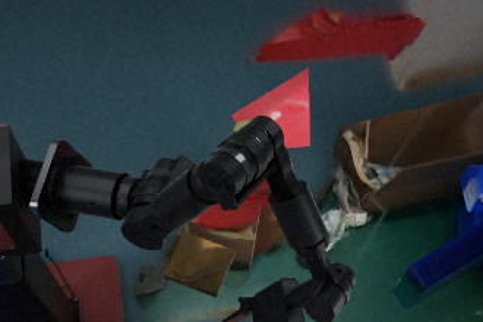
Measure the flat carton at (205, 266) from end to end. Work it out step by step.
Physical size: about 16.6 cm
Endpoints: (172, 253), (226, 274)
Size in pixels = sqrt((226 - 172)^2 + (274 - 253)^2) = 58 px
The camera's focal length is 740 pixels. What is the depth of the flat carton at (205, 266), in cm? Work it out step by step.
Depth = focal length * physical size / size in pixels = 740 * 16.6 / 58 = 211.8 cm
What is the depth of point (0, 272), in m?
1.70
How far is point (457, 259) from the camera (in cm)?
244.6
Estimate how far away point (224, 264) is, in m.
2.14
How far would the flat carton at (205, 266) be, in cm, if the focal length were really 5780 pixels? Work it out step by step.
Depth = focal length * physical size / size in pixels = 5780 * 16.6 / 58 = 1654.3 cm
